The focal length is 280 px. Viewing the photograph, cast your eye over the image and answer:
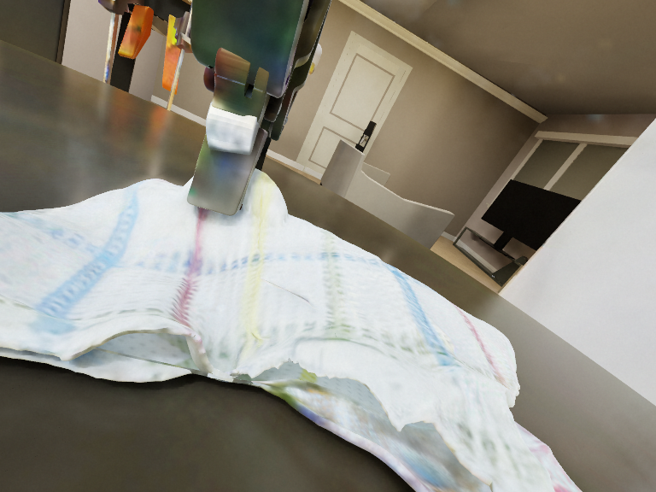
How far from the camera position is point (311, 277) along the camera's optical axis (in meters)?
0.103

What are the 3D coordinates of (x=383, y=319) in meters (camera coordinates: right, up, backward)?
(0.017, -0.023, -0.087)

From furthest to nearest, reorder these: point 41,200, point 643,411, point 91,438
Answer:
point 643,411, point 41,200, point 91,438

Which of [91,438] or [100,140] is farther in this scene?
[100,140]

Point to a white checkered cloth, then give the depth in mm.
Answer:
(95,314), 63 mm

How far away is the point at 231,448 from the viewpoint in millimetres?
66

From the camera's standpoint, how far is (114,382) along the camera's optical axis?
0.065 m

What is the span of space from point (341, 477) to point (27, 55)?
1.589 feet

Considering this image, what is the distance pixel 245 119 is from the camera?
0.304ft

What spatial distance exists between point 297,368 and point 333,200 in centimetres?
28.6

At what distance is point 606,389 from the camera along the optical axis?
8.67 inches

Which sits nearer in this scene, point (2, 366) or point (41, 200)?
point (2, 366)

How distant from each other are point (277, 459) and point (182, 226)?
89mm

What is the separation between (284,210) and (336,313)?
0.172 feet

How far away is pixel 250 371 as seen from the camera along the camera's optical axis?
0.071 m

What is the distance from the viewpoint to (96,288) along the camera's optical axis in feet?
0.256

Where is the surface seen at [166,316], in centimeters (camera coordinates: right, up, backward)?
(-4.2, -1.8, -6.9)

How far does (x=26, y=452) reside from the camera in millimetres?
48
